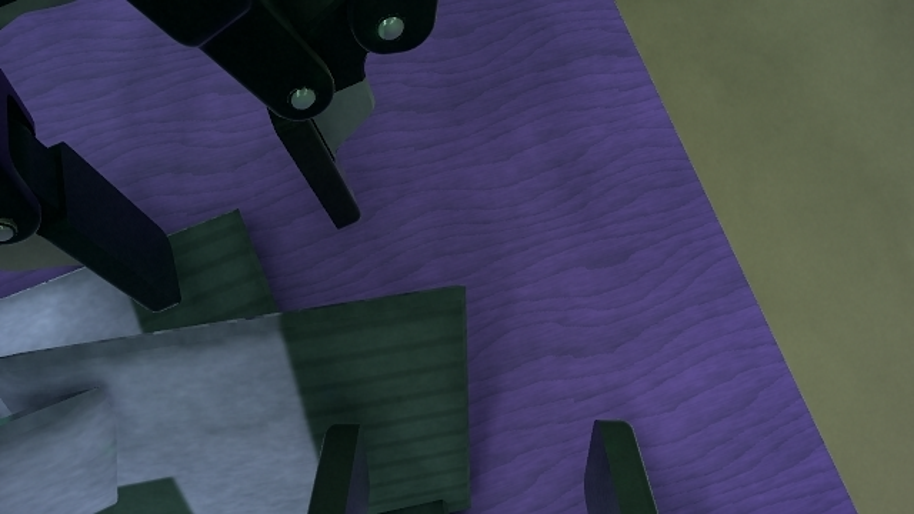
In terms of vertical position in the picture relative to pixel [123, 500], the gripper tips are further up.
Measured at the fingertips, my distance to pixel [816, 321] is 20.1 cm.
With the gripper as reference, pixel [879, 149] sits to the right.
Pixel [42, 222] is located 9.0 cm from the end effector's fingertips.
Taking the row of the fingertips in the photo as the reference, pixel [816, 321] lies above it.
